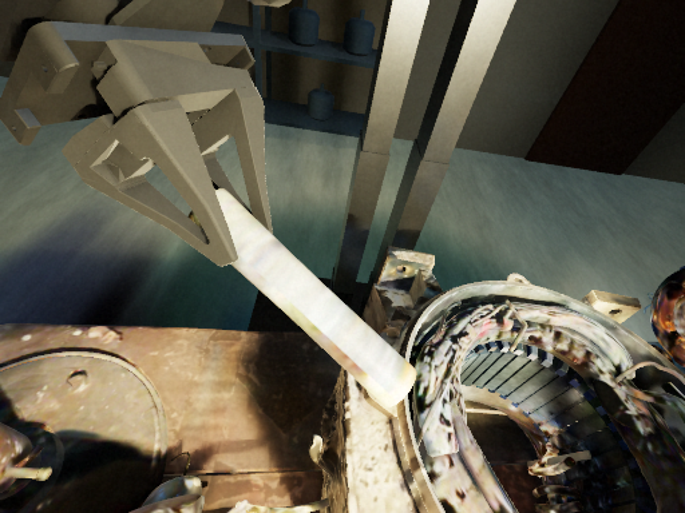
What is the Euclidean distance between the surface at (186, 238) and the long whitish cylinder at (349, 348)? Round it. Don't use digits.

ten centimetres

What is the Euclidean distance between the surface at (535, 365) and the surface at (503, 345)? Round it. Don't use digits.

four centimetres

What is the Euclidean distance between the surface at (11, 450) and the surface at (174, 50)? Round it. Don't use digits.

thirty centimetres

